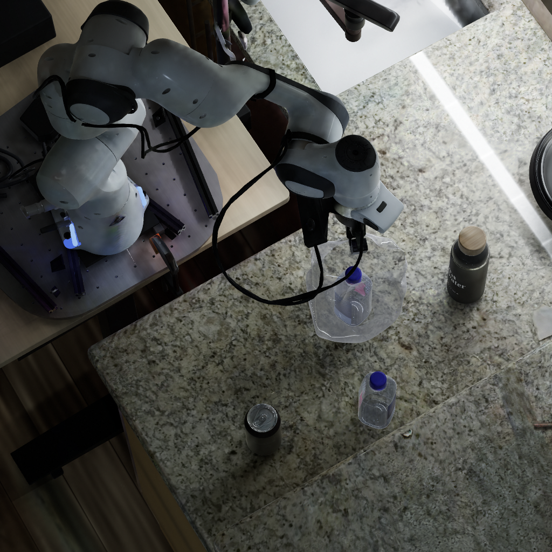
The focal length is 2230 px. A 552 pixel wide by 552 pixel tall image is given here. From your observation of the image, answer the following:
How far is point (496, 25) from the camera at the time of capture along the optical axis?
445.4 cm

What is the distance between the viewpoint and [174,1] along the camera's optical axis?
16.192ft

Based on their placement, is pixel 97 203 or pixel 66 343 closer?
pixel 97 203

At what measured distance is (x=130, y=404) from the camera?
4155 mm

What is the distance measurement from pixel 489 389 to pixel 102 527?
1.312m

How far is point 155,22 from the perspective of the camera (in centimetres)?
452.7

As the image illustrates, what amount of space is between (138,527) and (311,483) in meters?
1.135

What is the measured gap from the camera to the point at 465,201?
4.302 meters

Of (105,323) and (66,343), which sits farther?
(66,343)

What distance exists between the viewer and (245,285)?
13.924 ft

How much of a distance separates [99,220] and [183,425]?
41.5 centimetres

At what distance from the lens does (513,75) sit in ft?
14.463

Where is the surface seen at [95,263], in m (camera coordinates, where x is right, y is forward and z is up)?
(-0.349, 4.314, 0.023)

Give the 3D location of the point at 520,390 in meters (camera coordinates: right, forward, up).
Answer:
(0.440, 4.023, -0.205)

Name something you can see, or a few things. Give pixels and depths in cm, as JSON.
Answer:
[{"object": "blue capped water bottle", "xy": [375, 412], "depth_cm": 403.6}, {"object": "dark grey bottle", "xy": [463, 287], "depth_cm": 414.2}, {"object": "beverage can", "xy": [263, 432], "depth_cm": 399.6}]

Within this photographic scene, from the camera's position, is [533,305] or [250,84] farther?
[533,305]

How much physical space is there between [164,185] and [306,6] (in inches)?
22.24

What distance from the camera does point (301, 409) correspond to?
414.2cm
